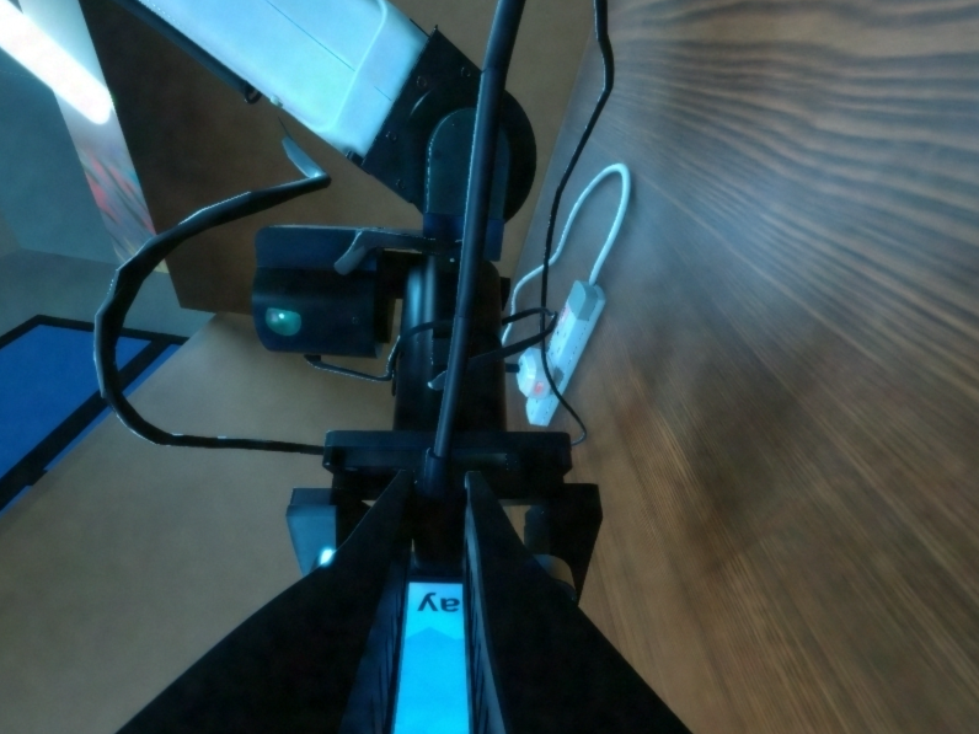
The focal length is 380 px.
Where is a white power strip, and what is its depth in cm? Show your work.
Pixel: (579, 316)
Edges: (554, 369), (593, 285)
Apparent size = √((593 − 554)² + (369 − 285)²) = 93 px
Real size ≈ 11.0 cm
Depth = focal length × real size ÷ apparent size = 380 × 11.0 ÷ 93 = 44.9 cm
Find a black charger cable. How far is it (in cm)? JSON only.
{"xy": [486, 155], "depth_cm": 5.7}
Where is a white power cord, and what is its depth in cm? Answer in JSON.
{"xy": [573, 214], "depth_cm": 54.2}
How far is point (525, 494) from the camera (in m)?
0.14
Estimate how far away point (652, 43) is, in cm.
41.1
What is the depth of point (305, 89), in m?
0.15
